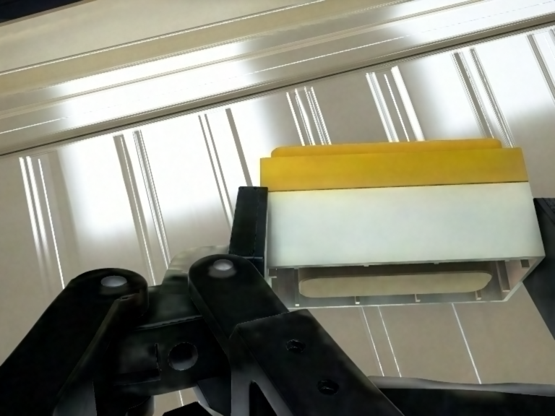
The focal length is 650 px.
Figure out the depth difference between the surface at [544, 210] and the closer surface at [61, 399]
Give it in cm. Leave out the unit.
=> 6
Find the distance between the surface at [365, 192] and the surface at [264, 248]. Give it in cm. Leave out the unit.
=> 4
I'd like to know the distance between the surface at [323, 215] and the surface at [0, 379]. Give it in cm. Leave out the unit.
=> 8
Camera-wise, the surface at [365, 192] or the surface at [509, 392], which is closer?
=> surface at [509, 392]
